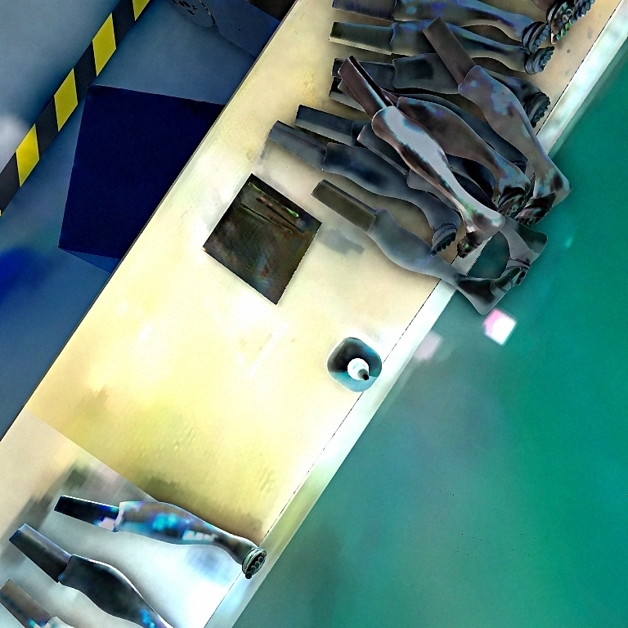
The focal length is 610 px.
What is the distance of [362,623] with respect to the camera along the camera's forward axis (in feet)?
2.424

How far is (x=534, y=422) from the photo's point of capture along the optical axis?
0.739 m

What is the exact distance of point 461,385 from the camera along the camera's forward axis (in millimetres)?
743

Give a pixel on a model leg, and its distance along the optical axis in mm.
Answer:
(518,132), 692 mm

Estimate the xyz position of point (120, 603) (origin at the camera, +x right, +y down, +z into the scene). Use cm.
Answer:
(-22.7, 34.0, 71.1)

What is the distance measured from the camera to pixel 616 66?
749mm

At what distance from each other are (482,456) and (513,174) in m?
0.337

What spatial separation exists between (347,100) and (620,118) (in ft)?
1.105

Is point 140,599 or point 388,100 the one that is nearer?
point 388,100

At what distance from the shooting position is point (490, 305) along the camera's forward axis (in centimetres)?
71.5

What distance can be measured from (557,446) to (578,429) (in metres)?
0.033

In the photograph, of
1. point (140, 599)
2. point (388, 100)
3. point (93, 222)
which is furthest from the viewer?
point (93, 222)

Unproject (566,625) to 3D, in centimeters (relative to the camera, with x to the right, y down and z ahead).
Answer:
(30.4, 37.6, 73.0)

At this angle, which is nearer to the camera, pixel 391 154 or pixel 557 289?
pixel 391 154

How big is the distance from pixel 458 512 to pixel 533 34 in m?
0.571

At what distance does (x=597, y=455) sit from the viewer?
73.5cm

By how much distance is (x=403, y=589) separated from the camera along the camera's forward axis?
0.738 meters

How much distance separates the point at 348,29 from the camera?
720mm
